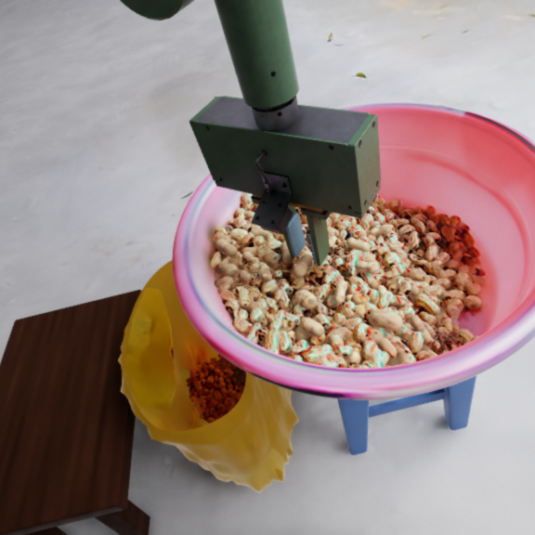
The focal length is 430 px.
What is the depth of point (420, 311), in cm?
49.1
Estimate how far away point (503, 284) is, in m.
0.485
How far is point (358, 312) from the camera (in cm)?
45.0
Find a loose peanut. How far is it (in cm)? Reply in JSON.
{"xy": [395, 324], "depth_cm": 41.9}
